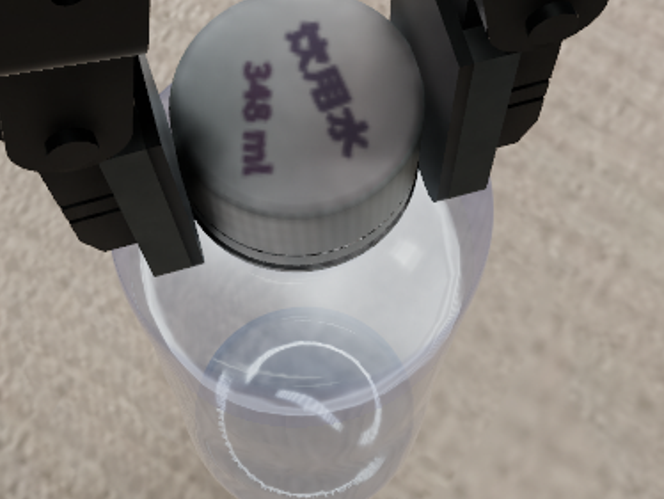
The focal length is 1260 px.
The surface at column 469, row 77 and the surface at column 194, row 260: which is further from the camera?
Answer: the surface at column 194, row 260
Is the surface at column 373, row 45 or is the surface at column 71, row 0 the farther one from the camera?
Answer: the surface at column 373, row 45
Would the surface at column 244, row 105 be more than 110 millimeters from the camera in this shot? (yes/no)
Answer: yes
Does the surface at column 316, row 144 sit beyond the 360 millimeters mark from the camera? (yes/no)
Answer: no
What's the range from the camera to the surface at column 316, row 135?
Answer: 146 millimeters
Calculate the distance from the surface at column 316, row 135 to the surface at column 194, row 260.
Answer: 23 millimeters
